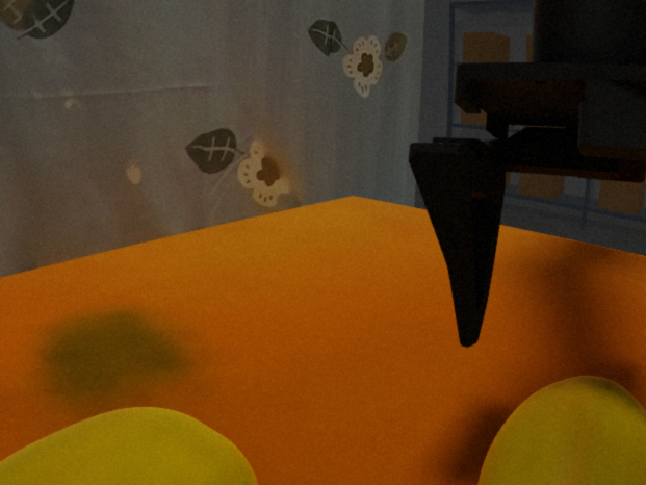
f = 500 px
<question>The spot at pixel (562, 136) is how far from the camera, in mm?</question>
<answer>184 mm</answer>
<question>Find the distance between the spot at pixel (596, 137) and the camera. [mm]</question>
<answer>135 mm</answer>
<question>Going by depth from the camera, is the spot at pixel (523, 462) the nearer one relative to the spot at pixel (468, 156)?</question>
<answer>yes</answer>
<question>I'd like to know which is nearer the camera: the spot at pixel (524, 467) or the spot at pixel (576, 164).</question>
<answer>the spot at pixel (524, 467)</answer>
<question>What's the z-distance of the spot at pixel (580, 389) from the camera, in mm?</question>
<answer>152 mm</answer>
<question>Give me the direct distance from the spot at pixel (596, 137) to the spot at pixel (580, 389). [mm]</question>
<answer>85 mm</answer>
